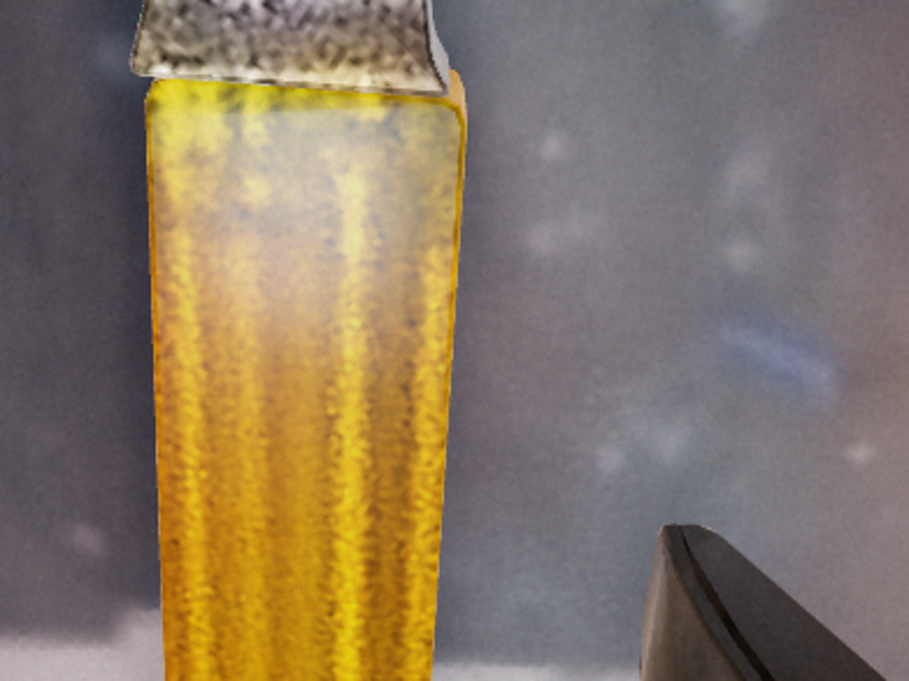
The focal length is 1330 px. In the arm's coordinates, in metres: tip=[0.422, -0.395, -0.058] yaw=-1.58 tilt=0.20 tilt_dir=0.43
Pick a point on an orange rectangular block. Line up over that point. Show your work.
Orange rectangular block: pixel (249, 370)
Going straight down, the gripper lands at: (297, 523)
Offset right in the picture ≈ -0.004 m
Offset up in the picture ≈ 0.014 m
Picture right, in the arm's axes = (cos(yaw), sin(yaw)) = (cos(-1.58), sin(-1.58)) = (-0.009, -1.000)
Picture up, in the arm's axes = (-sin(yaw), cos(yaw)) = (1.000, -0.009)
Move = offset right · picture right + offset up · picture up = -0.004 · (-0.009, -1.000) + 0.014 · (1.000, -0.009) = (0.014, 0.004) m
New position = tip + move = (0.422, -0.395) + (0.014, 0.004) = (0.436, -0.391) m
Length of the move = √(0.014² + 0.004²) = 0.015 m
Lined up to begin with (within 0.02 m)? 0.015 < 0.02, so yes
